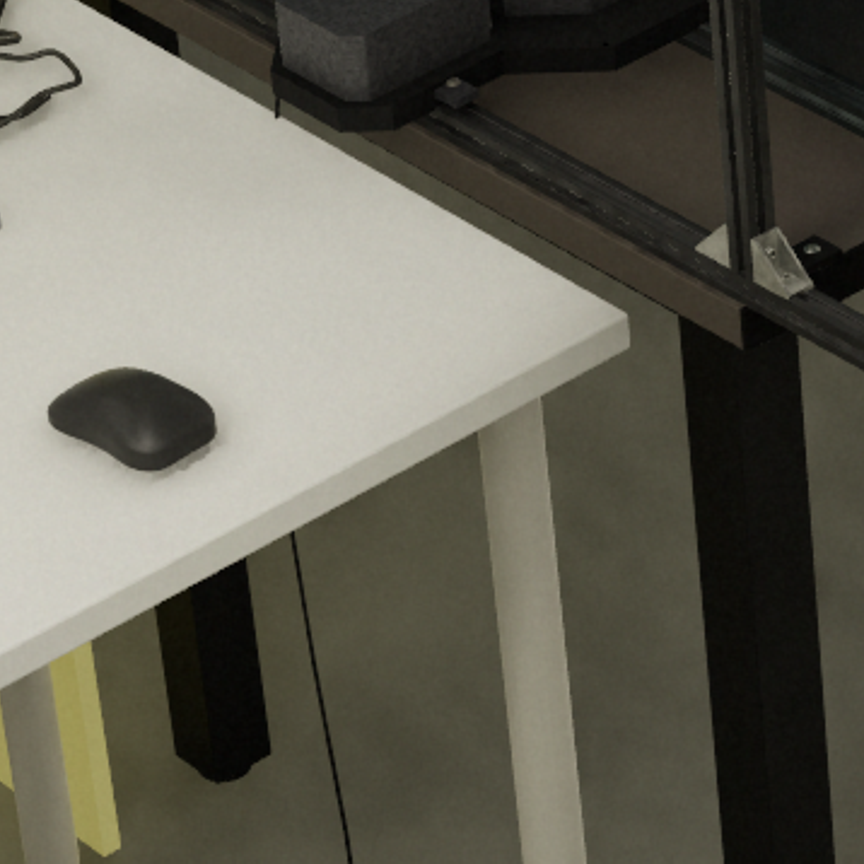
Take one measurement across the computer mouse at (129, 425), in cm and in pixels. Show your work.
Real size ≈ 5.5 cm
Endpoints: (113, 458), (155, 374)
Apparent size = √((155 - 113)² + (458 - 374)²) = 94 px
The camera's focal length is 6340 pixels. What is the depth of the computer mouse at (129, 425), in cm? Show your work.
Distance = focal length · real size / apparent size = 6340 · 5.5 / 94 = 371.0 cm
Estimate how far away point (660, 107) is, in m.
3.766
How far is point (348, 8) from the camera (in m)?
3.749
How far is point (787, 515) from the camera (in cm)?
376.6
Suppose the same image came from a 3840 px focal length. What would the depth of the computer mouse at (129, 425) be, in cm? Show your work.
Distance = focal length · real size / apparent size = 3840 · 5.5 / 94 = 224.7 cm
